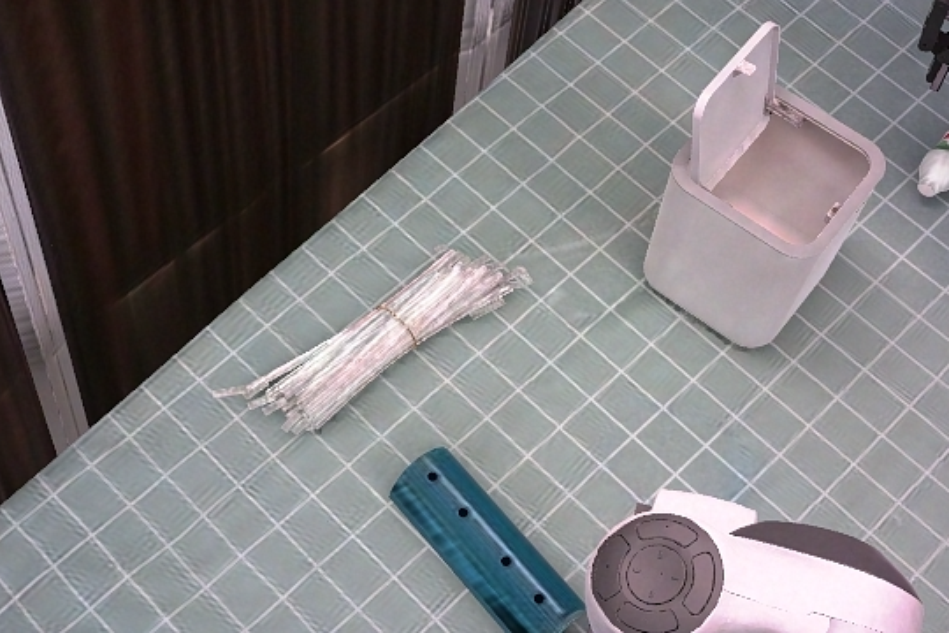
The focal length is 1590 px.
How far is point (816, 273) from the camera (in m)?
1.322
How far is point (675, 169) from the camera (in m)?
1.268
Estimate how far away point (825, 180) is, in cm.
135.5
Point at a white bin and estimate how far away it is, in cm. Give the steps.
Position in the image: (770, 181)
Edges: (680, 307), (813, 107)
Size in the image = √((813 - 680)² + (307 - 107)²) = 240 px
Real size ≈ 20.3 cm
Depth = focal length × real size / size in the image = 1590 × 20.3 / 240 = 134.5 cm
